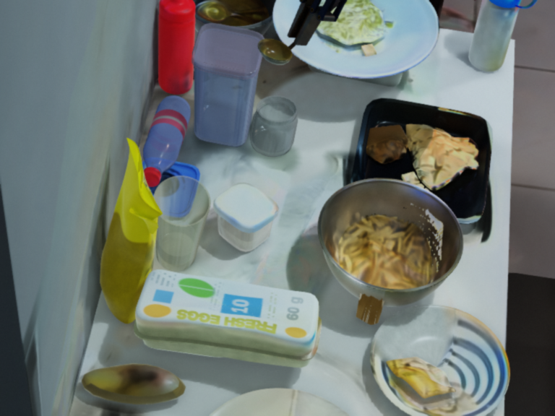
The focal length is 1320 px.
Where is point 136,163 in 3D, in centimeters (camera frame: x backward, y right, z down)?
(-176.9, -18.9, -6.0)

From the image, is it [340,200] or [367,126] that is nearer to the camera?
[340,200]

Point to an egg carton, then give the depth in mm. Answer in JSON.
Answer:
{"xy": [189, 318], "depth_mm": 1801}

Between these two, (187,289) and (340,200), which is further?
(340,200)

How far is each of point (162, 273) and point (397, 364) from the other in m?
0.358

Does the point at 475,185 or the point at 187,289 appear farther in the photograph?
the point at 475,185

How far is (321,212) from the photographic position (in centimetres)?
194.6

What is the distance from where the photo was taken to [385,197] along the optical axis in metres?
2.017

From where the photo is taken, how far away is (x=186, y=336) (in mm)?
1826

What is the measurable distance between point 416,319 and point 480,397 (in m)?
0.151

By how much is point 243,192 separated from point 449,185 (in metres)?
0.352

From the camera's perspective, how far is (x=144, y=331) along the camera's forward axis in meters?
1.830

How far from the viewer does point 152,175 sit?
2006 millimetres

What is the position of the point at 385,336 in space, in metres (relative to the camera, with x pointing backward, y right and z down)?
(-1.910, 0.156, 0.185)

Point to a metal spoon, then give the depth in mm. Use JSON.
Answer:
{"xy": [273, 54], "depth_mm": 1939}

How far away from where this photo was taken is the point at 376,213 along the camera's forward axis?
2030 mm

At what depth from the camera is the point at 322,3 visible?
222.1cm

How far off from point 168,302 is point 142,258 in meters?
0.070

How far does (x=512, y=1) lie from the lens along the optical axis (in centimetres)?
215.9
